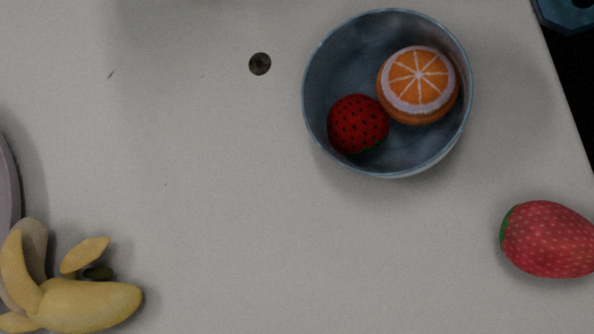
Please report the distance between the lens and the red strawberry located at column 535, row 235. A rough figure will do.
Around 34 centimetres

distance from camera to the orange located at column 407, row 78? A rough figure will do.
Around 38 centimetres

Calculate the distance from the red strawberry located at column 535, row 235 to the orange located at column 407, row 78. A rough figure will do.
Around 13 centimetres

Out of the point at column 469, row 69 and the point at column 233, row 84, which is closer in?
The point at column 469, row 69

Which is closest to the camera between the point at column 140, row 194 and the point at column 471, row 241?
The point at column 471, row 241

Depth estimate for the point at column 117, row 80, please. A rough figure will do.
Around 49 centimetres

Where along the depth axis is the point at column 349, row 236, counting from the camera? A rough figure will do.
Around 42 centimetres

